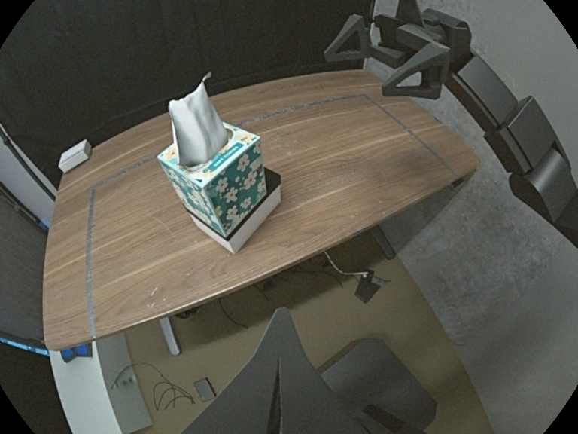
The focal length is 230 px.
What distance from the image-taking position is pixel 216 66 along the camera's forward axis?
699mm

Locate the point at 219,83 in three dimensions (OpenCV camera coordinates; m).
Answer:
(-0.271, -0.520, 0.764)

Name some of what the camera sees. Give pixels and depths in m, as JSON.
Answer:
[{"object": "teal floral tissue box", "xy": [239, 175], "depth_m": 0.313}, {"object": "white box", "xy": [75, 159], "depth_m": 0.591}]

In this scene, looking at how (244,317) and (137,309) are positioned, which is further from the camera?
(244,317)

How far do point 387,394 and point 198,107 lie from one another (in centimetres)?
116.9

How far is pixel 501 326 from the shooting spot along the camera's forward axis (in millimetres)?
666

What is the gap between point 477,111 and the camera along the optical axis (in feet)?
0.788

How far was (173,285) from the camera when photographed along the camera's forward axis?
403 mm

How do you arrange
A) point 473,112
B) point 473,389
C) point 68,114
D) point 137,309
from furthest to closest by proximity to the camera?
point 473,389 → point 68,114 → point 137,309 → point 473,112

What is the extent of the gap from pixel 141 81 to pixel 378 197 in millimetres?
848

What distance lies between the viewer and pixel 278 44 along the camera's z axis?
2.375ft

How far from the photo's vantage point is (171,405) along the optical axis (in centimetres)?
85.2

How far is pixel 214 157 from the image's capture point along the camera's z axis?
0.937 feet

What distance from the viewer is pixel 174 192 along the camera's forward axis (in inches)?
20.78

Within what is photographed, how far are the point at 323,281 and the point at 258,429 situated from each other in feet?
4.305

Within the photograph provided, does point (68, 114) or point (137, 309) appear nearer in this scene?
point (137, 309)

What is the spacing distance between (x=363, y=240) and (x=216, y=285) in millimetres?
1188

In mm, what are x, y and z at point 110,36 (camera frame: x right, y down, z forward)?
(-560, -565, 403)
